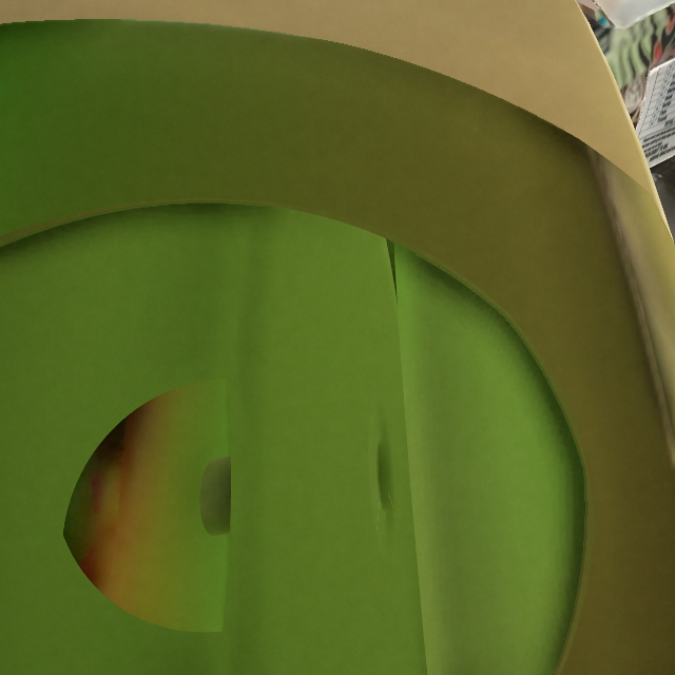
Q: If you measured from the camera, would point x=41, y=551 or point x=351, y=302 be closer?
A: point x=41, y=551
Q: Is point x=662, y=571 in excess of 30 millimetres from the lens?
A: no
Q: Compare the depth of point x=206, y=404 and point x=384, y=151; which is closer to the camera?
A: point x=384, y=151
Q: Guess how far point x=362, y=20 is from the lens.
A: approx. 17 millimetres
Q: Work out how far point x=7, y=285 is from the camera's viewpoint.
A: approx. 18 millimetres
